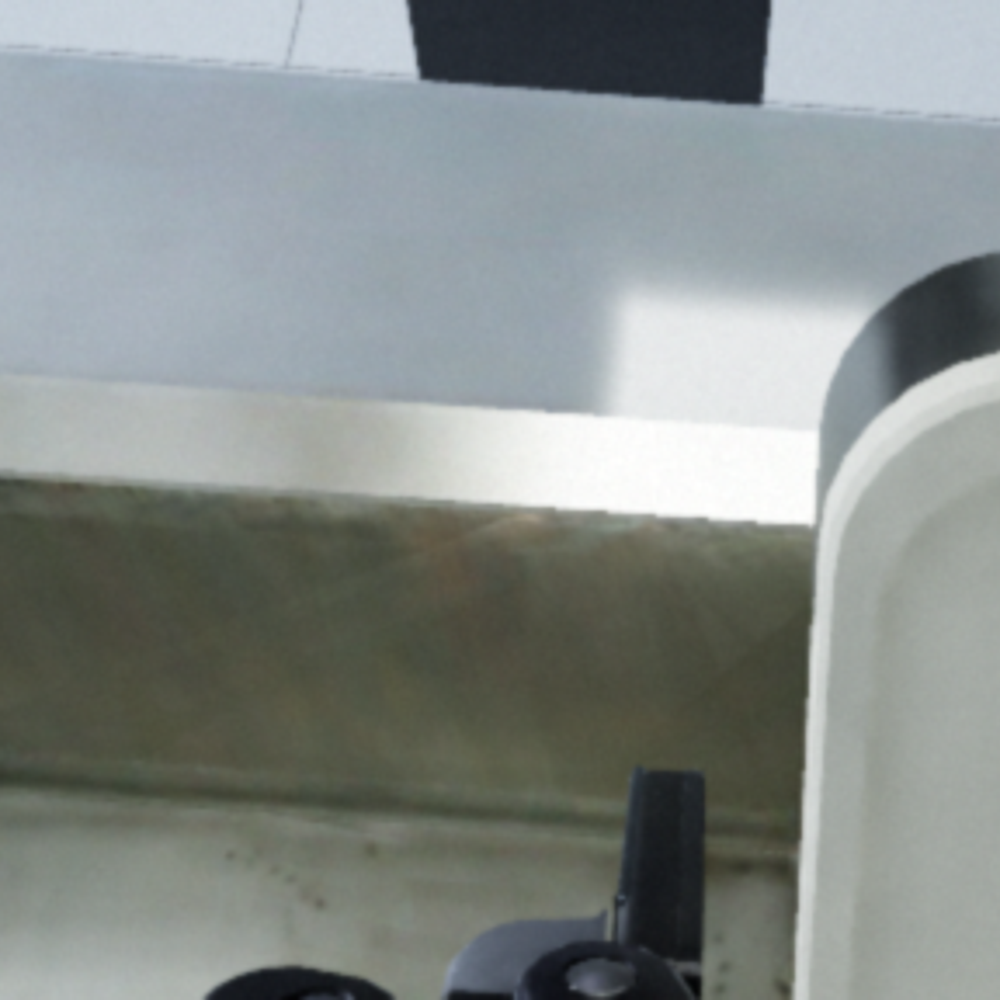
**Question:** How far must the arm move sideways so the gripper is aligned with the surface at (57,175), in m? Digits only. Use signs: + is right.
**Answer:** -0.166

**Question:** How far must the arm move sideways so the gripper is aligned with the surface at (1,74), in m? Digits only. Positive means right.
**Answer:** -0.182

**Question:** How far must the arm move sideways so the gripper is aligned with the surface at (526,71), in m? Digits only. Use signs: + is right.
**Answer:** -0.092

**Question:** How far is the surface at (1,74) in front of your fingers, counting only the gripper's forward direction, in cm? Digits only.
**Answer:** 23.2

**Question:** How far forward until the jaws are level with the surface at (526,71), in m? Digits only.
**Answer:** 0.429

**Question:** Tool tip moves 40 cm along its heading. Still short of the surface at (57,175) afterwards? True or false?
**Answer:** false

